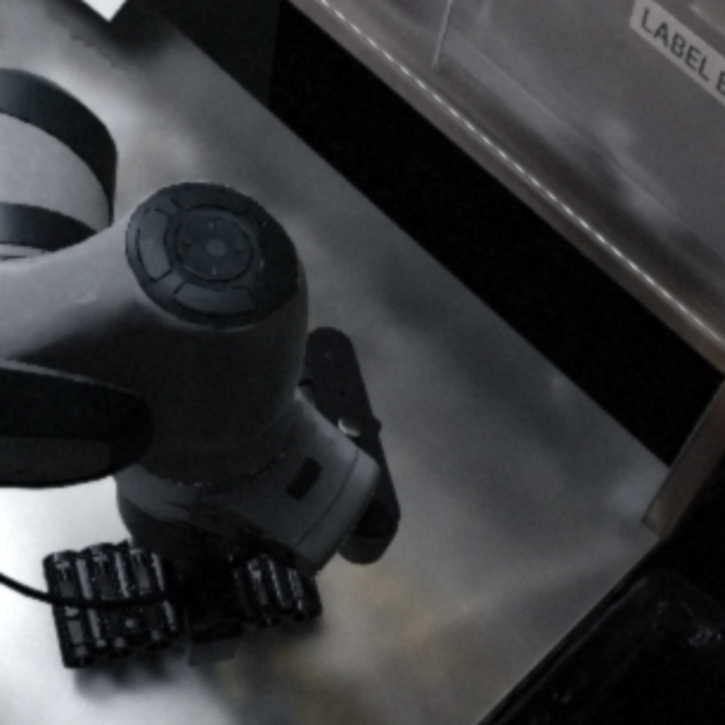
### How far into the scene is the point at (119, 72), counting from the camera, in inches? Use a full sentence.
The camera is separated from the point at (119, 72) by 48.4 inches.

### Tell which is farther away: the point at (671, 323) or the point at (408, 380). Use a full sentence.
Of the point at (671, 323) and the point at (408, 380), the more distant from the viewpoint is the point at (408, 380).

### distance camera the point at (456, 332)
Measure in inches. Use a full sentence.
From where the picture was taken, the point at (456, 332) is about 45.7 inches away.

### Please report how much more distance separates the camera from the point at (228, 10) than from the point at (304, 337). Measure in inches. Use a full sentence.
The extra depth of the point at (228, 10) over the point at (304, 337) is 57.5 inches.

